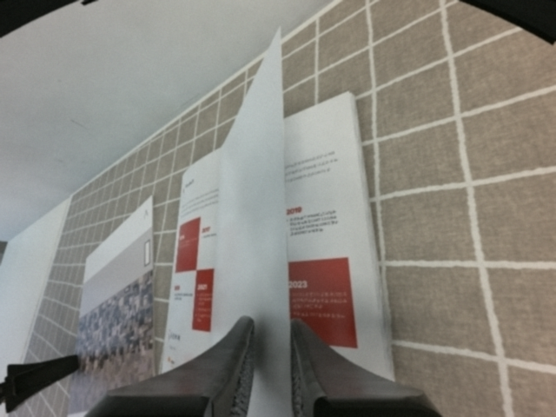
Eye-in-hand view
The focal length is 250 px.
- What is the distance between the camera and the brochure at (120, 283) in millimetres?
- 345 millimeters
- Quick one: depth of pixel (479, 271) in millimetres?
- 114 millimeters
- How far is the brochure at (120, 283) located from pixel (262, 103) in millimetres?
- 338 millimeters
- Work out how far pixel (383, 201) is from pixel (508, 188). I need it in millimetres.
- 55 millimeters
